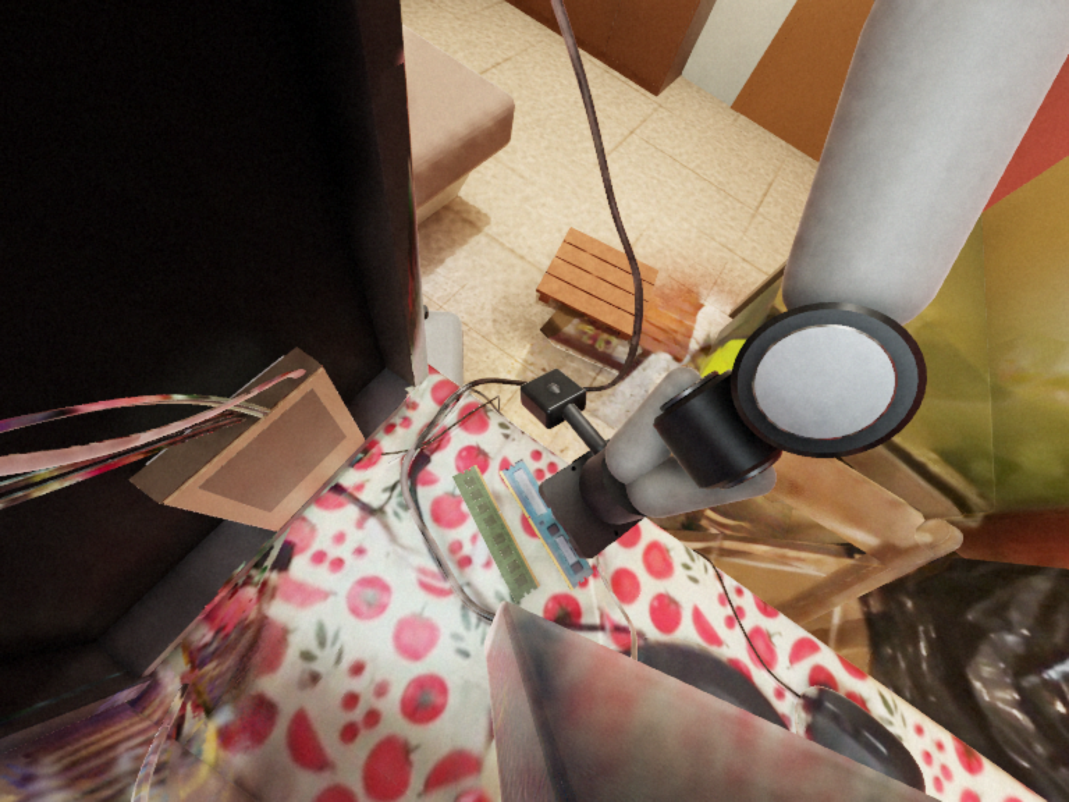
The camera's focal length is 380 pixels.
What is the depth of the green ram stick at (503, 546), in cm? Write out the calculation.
True span ≈ 13.1 cm
Opposite edges: (463, 470), (528, 594)
Apparent span = √((528 − 463)² + (594 − 470)²) = 140 px
Distance from the camera = focal length × true span ÷ apparent span = 380 × 13.1 ÷ 140 = 35.6 cm
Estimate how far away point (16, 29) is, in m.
0.097
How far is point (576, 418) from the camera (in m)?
0.294
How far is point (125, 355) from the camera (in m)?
0.168
